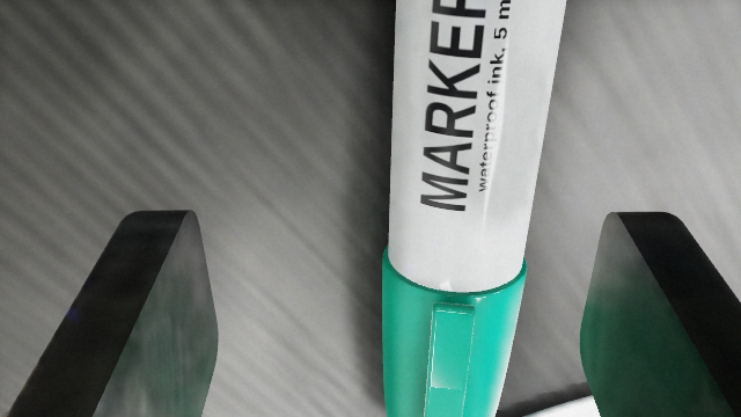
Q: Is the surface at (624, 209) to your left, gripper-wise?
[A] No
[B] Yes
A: A
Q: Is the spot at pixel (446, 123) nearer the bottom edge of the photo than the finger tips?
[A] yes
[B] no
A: B
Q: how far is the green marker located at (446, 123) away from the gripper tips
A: 18 mm
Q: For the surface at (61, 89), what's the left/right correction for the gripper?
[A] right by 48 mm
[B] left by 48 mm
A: B
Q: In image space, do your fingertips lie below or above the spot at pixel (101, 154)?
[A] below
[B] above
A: A
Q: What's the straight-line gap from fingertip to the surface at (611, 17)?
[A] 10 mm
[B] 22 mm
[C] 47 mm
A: C
